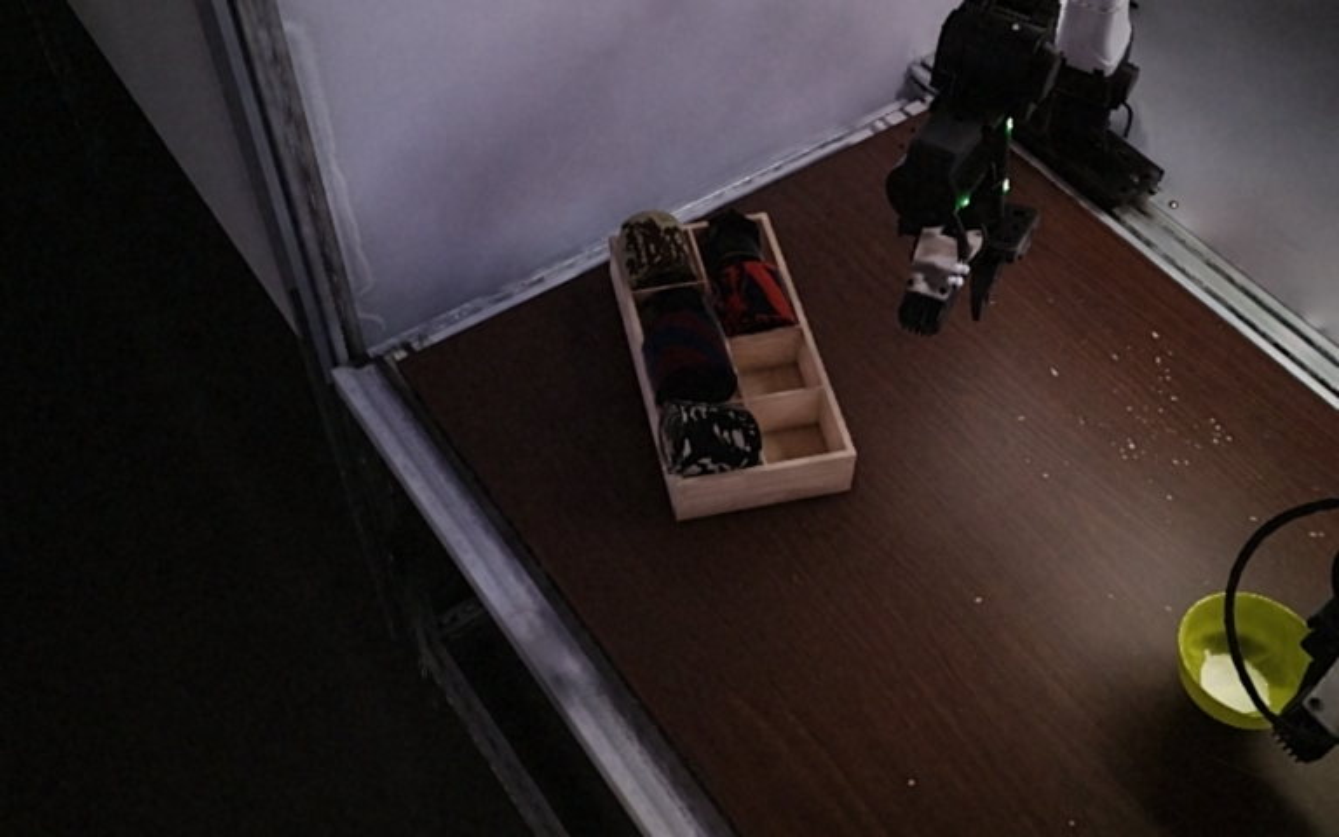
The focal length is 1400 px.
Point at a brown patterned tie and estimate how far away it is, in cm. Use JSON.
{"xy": [649, 234], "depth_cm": 133.0}
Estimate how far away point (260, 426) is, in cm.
225.7
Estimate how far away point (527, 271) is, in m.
1.485
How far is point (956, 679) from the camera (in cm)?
113.8
